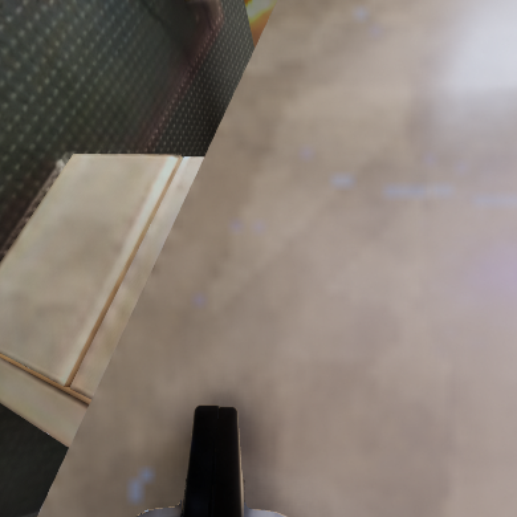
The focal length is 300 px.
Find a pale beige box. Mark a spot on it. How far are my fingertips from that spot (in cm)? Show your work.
Where the fingertips would meet: at (217, 431), depth ≈ 8.9 cm
Pale beige box: at (47, 289), depth ≈ 46.8 cm
Forward = object depth - fingertip depth = 46.8 - 8.9 = 37.9 cm
Right of the fingertips ≈ -28.0 cm
Down from the fingertips ≈ -0.8 cm
Distance = √(forward² + right² + down²) = √(37.9² + (-28.0)² + (-0.8)²) = 47.1 cm
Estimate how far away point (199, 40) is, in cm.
106.2
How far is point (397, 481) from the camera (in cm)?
7.7
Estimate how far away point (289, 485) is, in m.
0.084
